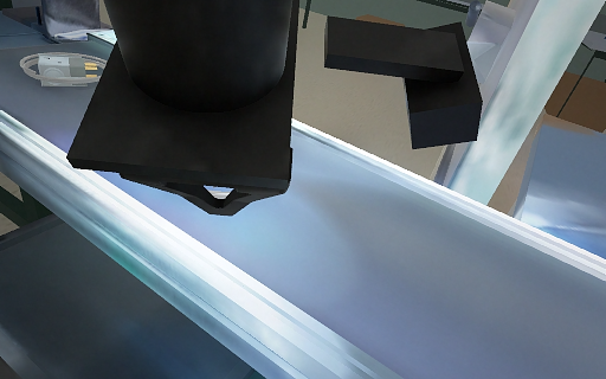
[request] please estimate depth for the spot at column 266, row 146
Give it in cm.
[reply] about 12.2 centimetres
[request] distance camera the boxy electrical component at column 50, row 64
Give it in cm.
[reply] about 38.5 centimetres
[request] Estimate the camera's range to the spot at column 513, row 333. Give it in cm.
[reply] about 23.8 centimetres
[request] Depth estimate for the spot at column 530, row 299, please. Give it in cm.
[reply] about 26.8 centimetres
